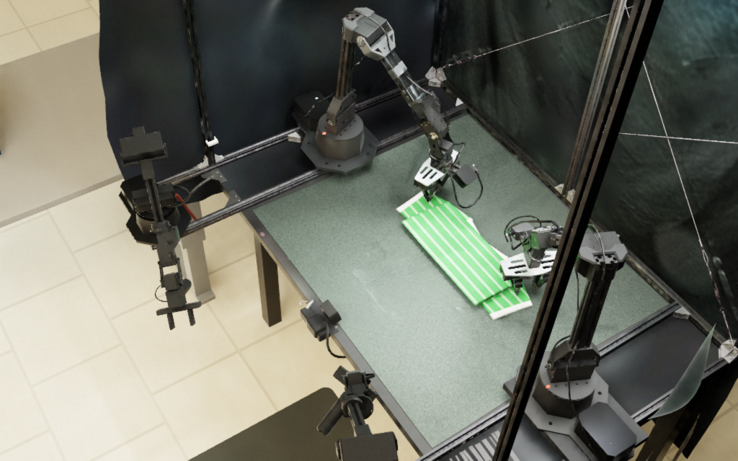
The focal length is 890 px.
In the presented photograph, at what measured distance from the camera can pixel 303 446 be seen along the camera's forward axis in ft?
9.014

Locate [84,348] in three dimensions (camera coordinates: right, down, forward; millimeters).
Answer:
(-943, 393, 2960)

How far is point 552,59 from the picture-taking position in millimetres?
2238

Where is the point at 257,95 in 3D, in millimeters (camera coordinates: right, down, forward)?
(-300, -364, 2400)

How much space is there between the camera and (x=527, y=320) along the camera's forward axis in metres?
2.153

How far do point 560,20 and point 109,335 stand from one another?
5.894 ft

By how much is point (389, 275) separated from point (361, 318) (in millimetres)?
150

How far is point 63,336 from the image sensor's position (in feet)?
9.813

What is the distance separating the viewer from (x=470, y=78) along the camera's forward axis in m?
2.590

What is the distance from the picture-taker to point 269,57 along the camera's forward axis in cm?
237.1

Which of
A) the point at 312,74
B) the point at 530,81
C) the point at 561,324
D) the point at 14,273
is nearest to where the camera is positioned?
the point at 561,324

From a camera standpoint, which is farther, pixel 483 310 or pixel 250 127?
pixel 250 127

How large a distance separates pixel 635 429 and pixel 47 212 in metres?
2.335

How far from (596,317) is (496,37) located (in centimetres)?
94.1

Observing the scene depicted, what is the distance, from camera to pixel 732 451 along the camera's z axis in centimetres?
277.7

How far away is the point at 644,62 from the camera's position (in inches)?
77.54

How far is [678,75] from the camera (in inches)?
74.80

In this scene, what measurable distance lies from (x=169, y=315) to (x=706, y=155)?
1.239 m

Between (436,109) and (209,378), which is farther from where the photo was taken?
(209,378)

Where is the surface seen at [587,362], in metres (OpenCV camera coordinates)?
(0.460, 0.278, 1.877)

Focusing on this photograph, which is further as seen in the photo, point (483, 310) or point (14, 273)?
point (14, 273)

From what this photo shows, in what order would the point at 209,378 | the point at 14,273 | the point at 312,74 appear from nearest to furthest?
the point at 312,74 → the point at 209,378 → the point at 14,273

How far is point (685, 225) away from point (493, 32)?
74.0cm
